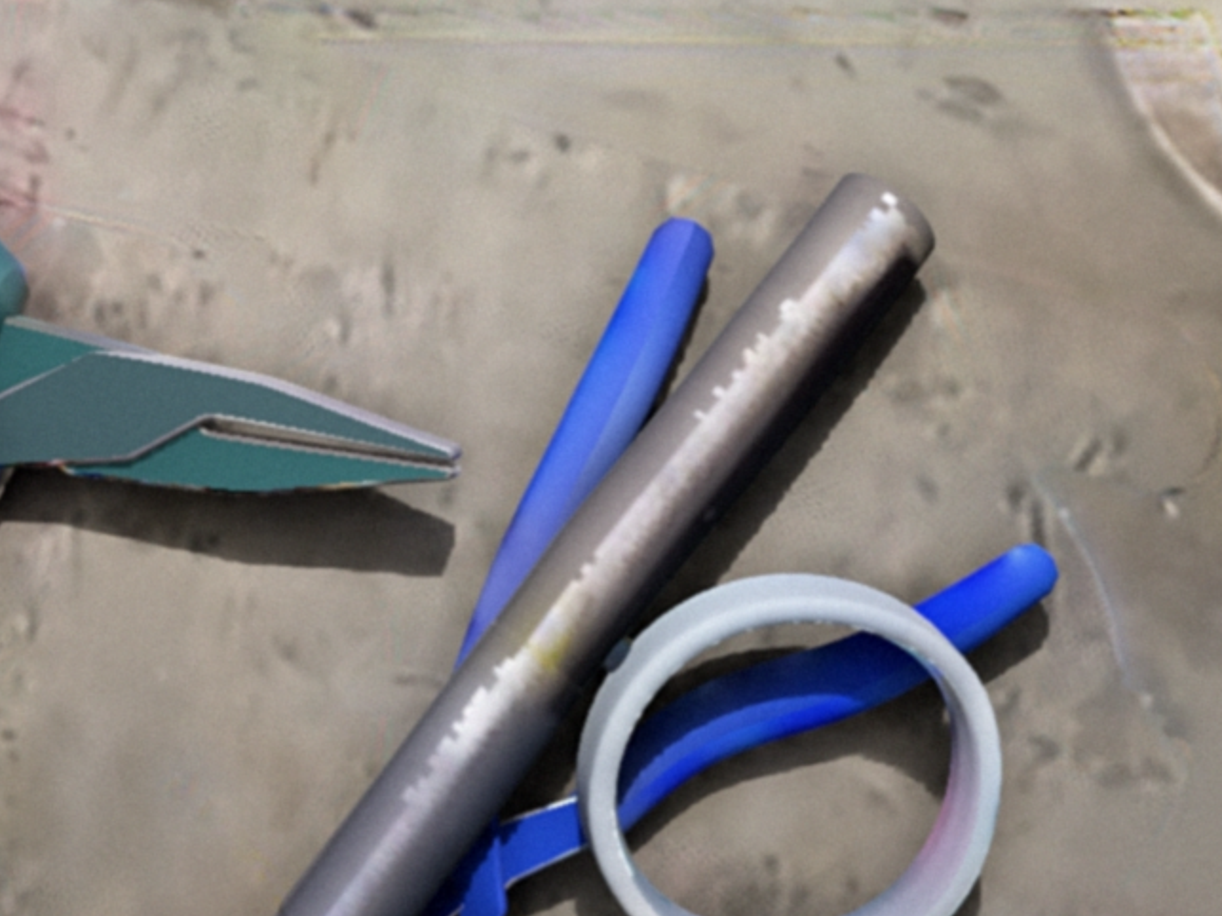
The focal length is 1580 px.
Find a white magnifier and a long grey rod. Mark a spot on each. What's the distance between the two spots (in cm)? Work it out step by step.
White magnifier: pixel (721, 799), depth ≈ 23.6 cm
Long grey rod: pixel (675, 481), depth ≈ 23.0 cm
Offset in the image plane ≈ 4.8 cm
Depth offset = 23.6 - 23.0 = 0.6 cm
Total distance = √(offset in the image plane² + depth offset²) = √(4.8² + 0.6²) = 4.8 cm
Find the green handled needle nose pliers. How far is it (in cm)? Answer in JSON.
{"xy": [114, 419], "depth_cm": 22.8}
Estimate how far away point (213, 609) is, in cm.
24.6
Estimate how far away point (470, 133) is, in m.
0.247
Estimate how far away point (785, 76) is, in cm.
25.1
